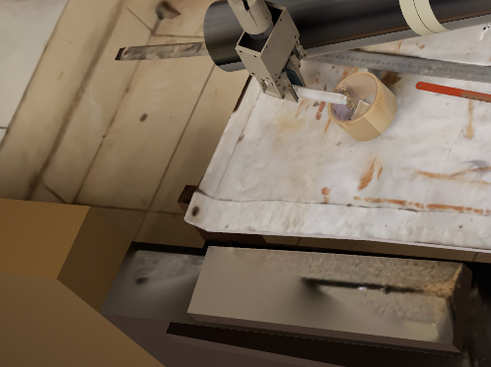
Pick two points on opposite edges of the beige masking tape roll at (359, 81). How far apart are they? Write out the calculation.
True size ~ 8.6 cm
Edges: (341, 127), (384, 84)
Size in the image = sqrt((384 - 341)**2 + (127 - 84)**2) = 61 px
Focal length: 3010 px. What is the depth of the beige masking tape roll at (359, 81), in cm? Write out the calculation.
Distance = focal length * true size / size in the image = 3010 * 8.6 / 61 = 424.4 cm
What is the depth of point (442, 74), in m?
4.21
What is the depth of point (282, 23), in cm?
410.1
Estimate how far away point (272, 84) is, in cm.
415.6
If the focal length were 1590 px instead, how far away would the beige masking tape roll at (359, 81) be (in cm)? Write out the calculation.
Distance = focal length * true size / size in the image = 1590 * 8.6 / 61 = 224.2 cm
